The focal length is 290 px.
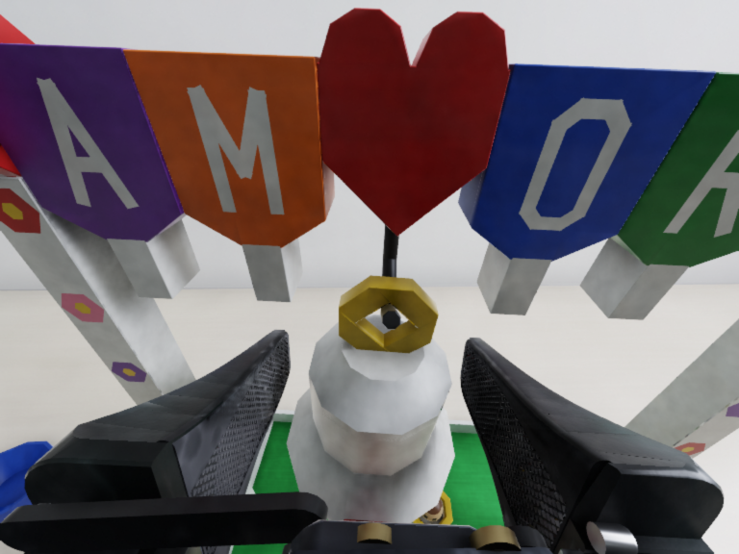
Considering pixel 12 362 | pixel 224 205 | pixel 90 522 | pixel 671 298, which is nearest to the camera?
pixel 90 522

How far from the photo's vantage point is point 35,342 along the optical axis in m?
0.361

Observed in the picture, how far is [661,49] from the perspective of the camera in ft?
1.028

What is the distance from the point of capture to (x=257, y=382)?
9.1 centimetres

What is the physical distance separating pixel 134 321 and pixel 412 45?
13.83 inches

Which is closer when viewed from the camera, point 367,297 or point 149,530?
point 149,530

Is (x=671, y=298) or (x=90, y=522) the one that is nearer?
(x=90, y=522)

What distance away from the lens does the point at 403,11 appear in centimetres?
28.3

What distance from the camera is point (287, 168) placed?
0.059 metres

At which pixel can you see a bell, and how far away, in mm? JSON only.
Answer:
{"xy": [357, 413], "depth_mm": 86}

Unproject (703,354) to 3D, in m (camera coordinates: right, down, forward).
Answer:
(0.123, 0.028, 0.105)

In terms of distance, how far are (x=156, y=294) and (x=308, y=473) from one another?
85mm

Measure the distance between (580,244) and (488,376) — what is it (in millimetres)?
52

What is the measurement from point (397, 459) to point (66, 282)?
111 mm

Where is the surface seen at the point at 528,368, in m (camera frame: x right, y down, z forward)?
(0.196, 0.113, 0.352)

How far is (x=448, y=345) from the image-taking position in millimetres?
379

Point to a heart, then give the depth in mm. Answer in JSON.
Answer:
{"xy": [394, 142], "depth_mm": 55}

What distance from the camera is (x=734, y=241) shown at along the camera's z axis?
64mm

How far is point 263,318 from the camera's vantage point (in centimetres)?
40.9
